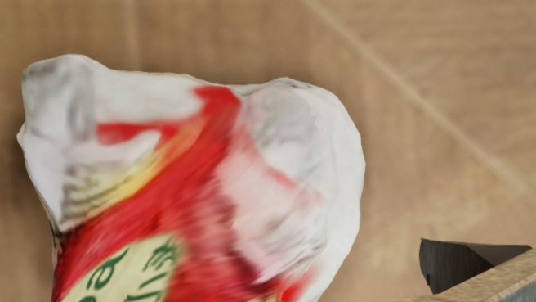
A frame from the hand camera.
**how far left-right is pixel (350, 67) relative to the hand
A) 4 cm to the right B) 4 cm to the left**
A

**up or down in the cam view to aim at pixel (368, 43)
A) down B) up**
B

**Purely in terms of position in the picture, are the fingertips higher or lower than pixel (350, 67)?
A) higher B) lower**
B

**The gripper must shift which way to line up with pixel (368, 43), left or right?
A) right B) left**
A

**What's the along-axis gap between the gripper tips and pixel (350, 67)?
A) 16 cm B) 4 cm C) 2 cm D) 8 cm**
C

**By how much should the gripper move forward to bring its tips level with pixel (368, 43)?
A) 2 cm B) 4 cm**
A

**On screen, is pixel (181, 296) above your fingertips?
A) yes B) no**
B

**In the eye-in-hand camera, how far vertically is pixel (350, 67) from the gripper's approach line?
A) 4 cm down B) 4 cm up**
B

